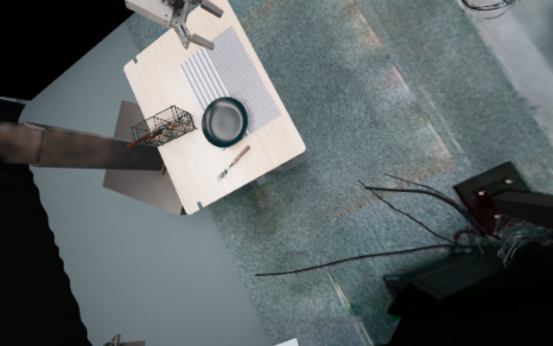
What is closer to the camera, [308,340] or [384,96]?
[384,96]

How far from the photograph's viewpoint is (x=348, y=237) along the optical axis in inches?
57.93

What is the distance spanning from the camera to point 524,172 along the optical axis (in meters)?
1.24

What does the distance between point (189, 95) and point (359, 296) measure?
4.951ft

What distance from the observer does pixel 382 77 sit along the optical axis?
143.4 cm

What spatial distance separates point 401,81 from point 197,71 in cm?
118.9

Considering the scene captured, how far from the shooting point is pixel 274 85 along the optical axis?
1.62m

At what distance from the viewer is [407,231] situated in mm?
1385

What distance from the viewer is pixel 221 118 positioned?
96.4 cm

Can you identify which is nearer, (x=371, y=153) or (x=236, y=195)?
(x=371, y=153)

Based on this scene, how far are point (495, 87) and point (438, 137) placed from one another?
15.17 inches

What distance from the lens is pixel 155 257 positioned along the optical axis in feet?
6.08

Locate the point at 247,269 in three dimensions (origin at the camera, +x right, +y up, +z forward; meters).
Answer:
(-0.208, -0.693, 1.647)

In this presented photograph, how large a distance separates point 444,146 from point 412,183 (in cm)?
27.7

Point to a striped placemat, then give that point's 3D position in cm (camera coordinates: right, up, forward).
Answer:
[228,65], at (-20.3, 45.6, 96.9)

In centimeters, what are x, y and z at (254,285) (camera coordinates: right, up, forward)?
(-15.7, -79.8, 163.1)

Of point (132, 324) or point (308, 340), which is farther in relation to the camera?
point (132, 324)

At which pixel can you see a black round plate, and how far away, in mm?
(227, 125), 957 mm

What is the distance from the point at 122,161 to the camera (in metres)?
1.09
